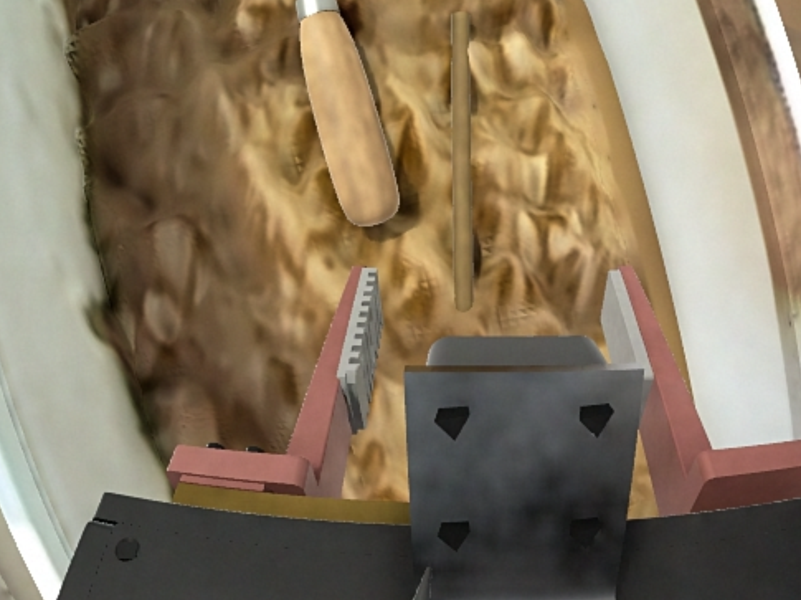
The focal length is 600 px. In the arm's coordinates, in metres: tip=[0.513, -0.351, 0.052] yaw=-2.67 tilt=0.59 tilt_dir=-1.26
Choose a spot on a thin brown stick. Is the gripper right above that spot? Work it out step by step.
Thin brown stick: at (458, 61)
Where the gripper would land: (473, 283)
Gap right in the picture ≈ -0.006 m
Gap up in the picture ≈ 0.079 m
Picture right, in the arm's axes = (cos(yaw), sin(yaw)) = (cos(-2.67), sin(-2.67)) = (-0.891, -0.454)
Picture up, in the arm's axes = (-sin(yaw), cos(yaw)) = (0.454, -0.891)
Move = gap right · picture right + gap up · picture up = -0.006 · (-0.891, -0.454) + 0.079 · (0.454, -0.891) = (0.041, -0.068) m
Goal = tip + move = (0.513, -0.351) + (0.041, -0.068) = (0.554, -0.419) m
Distance to move = √(0.041² + (-0.068)²) = 0.079 m
Lined up (within 0.02 m)? 0.079 ≥ 0.02, so no
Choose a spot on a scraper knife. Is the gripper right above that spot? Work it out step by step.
Scraper knife: at (365, 182)
Where the gripper would land: (473, 283)
Gap right in the picture ≈ -0.036 m
Gap up in the picture ≈ 0.034 m
Picture right, in the arm's axes = (cos(yaw), sin(yaw)) = (cos(-2.67), sin(-2.67)) = (-0.891, -0.454)
Picture up, in the arm's axes = (-sin(yaw), cos(yaw)) = (0.454, -0.891)
Move = gap right · picture right + gap up · picture up = -0.036 · (-0.891, -0.454) + 0.034 · (0.454, -0.891) = (0.048, -0.014) m
Goal = tip + move = (0.513, -0.351) + (0.048, -0.014) = (0.561, -0.365) m
Distance to move = √(0.048² + (-0.014)²) = 0.050 m
Lined up (within 0.02 m)? 0.050 ≥ 0.02, so no
